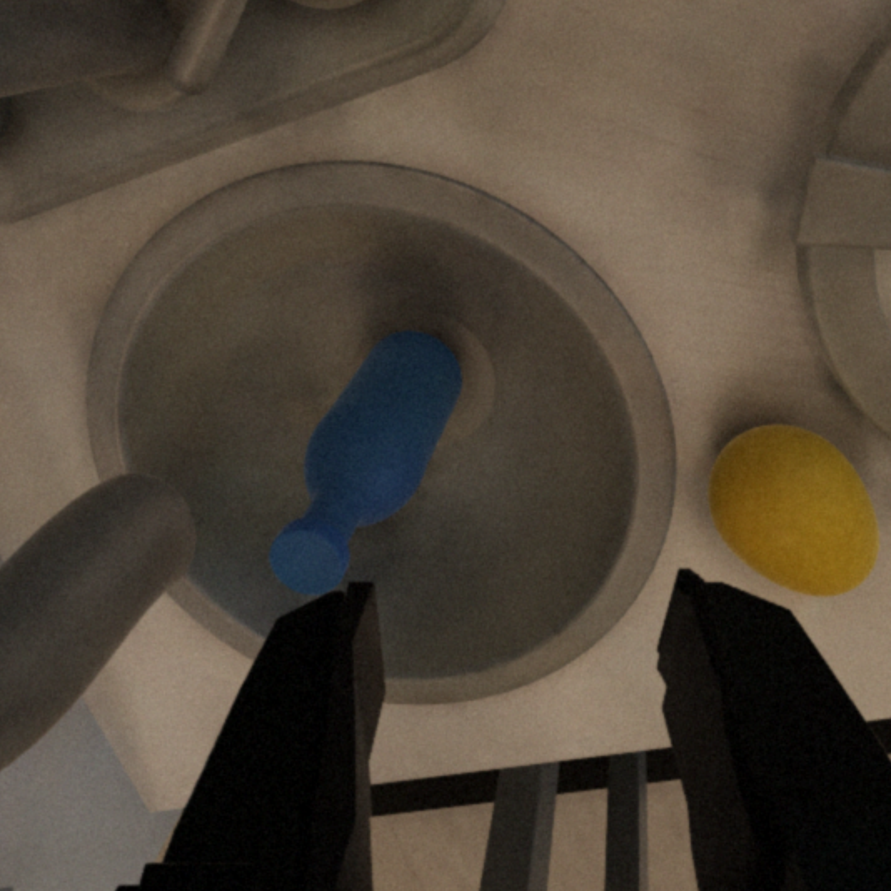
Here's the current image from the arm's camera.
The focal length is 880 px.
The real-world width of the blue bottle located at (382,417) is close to 3.1 cm.
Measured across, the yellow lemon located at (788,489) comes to 4.1 cm.
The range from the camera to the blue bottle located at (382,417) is 22.8 cm.
